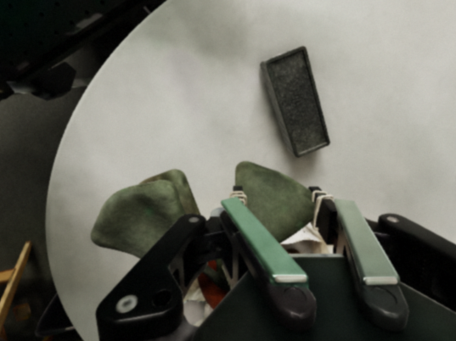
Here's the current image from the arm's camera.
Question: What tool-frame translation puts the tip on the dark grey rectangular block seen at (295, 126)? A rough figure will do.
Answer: 2 in right, then 1 in up, then 5 in forward

